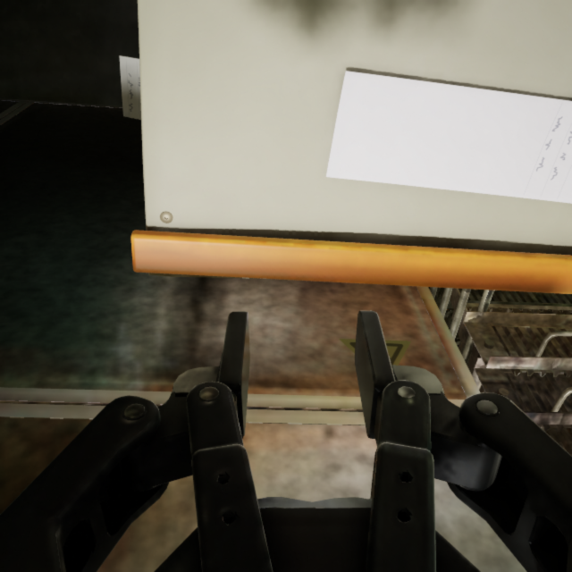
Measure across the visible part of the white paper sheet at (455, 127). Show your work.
Actual size ≈ 7.1 cm
Endpoints: (448, 189), (460, 86)
Apparent size = √((460 - 448)² + (189 - 86)²) = 104 px
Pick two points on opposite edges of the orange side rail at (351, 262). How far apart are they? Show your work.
Actual size ≈ 3.2 cm
Endpoints: (350, 283), (352, 242)
Apparent size = √((352 - 350)² + (283 - 242)²) = 41 px
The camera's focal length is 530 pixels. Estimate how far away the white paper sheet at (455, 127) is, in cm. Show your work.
Depth = focal length · actual size / apparent size = 530 · 7.1 / 104 = 36.2 cm
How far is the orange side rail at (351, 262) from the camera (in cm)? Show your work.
Depth = focal length · actual size / apparent size = 530 · 3.2 / 41 = 41.4 cm
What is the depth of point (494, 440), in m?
0.121
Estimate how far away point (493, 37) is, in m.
0.331
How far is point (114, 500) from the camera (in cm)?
13.4
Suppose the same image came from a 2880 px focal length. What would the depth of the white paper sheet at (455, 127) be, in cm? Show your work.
Depth = focal length · actual size / apparent size = 2880 · 7.1 / 104 = 196.6 cm
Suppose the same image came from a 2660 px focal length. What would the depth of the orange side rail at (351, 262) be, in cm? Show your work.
Depth = focal length · actual size / apparent size = 2660 · 3.2 / 41 = 207.6 cm
